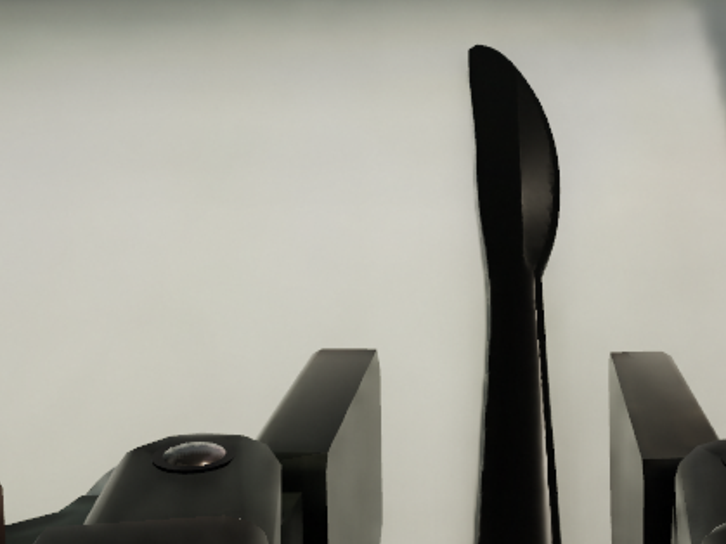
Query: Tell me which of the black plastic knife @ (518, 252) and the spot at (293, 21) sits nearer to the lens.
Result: black plastic knife @ (518, 252)
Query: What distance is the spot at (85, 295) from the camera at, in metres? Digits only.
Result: 0.211
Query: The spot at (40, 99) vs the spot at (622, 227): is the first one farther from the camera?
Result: Yes
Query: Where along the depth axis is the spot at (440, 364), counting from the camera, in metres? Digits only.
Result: 0.195
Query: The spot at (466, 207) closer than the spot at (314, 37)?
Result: Yes
